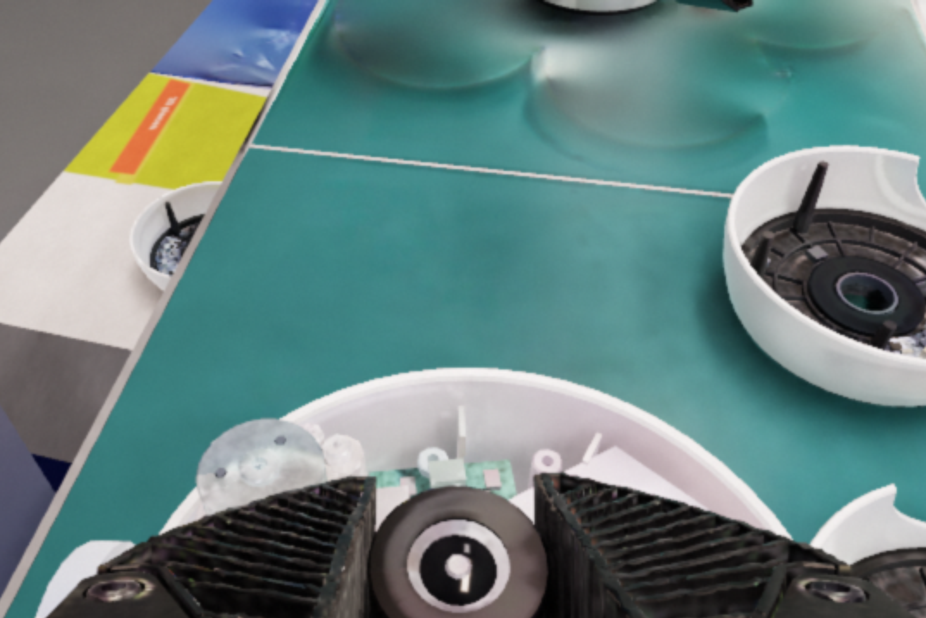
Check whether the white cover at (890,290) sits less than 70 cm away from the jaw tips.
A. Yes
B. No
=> A
